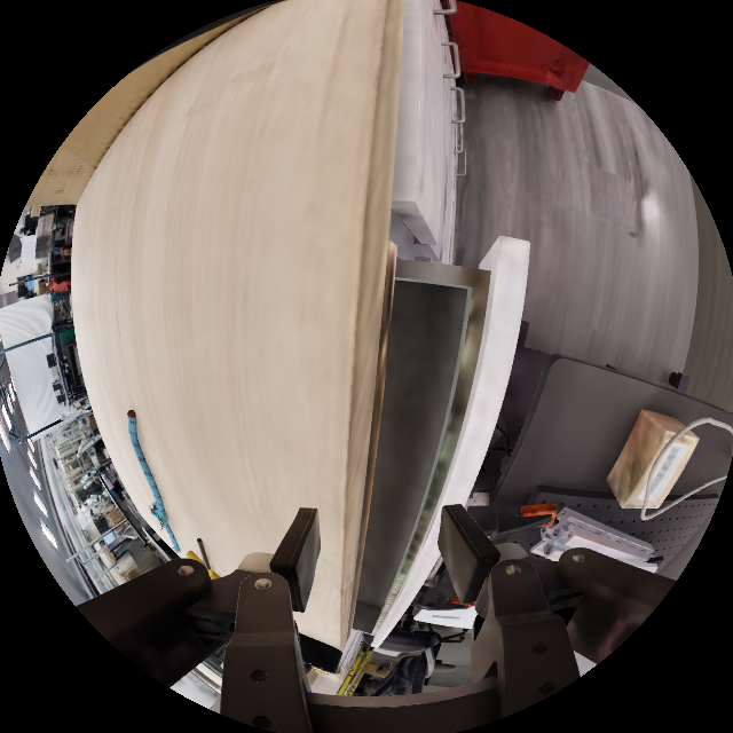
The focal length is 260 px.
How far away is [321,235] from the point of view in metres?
0.093

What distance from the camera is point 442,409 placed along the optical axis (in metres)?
0.259

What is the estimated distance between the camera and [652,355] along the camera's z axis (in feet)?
1.949

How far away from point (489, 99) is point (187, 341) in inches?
49.99

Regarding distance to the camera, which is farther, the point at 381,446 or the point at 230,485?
the point at 381,446

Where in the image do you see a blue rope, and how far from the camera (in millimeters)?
(165, 518), 312 millimeters

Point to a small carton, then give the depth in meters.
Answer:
[640, 440], 0.146 meters

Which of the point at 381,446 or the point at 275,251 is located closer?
the point at 275,251

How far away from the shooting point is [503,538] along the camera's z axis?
9.72 inches

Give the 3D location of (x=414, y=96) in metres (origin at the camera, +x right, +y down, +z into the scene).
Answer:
(0.028, -0.156, 0.090)

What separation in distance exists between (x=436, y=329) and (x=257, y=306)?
174mm

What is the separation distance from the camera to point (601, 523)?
0.181 meters

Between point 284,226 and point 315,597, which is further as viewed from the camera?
point 315,597

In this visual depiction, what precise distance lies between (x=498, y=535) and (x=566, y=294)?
34.40 inches

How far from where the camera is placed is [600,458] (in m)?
0.185

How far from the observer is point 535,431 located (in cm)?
20.7

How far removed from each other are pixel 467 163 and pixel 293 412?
102.9 cm

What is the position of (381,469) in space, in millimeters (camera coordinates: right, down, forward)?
(19, 128, 308)

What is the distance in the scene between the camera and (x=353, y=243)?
89 millimetres
